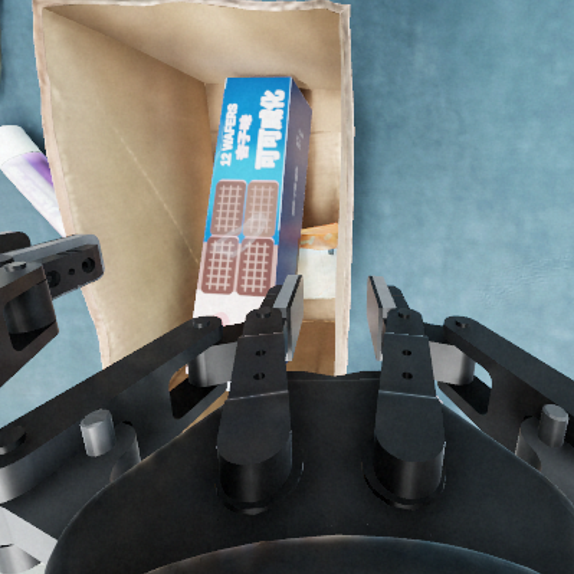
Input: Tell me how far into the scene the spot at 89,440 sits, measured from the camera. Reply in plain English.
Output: The distance from the camera to the spot at 89,440 is 0.081 m.
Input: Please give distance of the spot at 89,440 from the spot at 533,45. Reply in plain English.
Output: Measured in 3D, the distance from the spot at 89,440 to the spot at 533,45 is 0.352 m.
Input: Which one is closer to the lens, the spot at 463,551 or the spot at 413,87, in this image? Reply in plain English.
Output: Of the spot at 463,551 and the spot at 413,87, the one in front from the camera's view is the spot at 463,551.
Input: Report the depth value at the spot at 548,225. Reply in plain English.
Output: The camera sees the spot at 548,225 at a depth of 0.257 m.
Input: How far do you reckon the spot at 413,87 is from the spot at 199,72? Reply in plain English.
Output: The real-world distance between the spot at 413,87 and the spot at 199,72 is approximately 0.172 m.
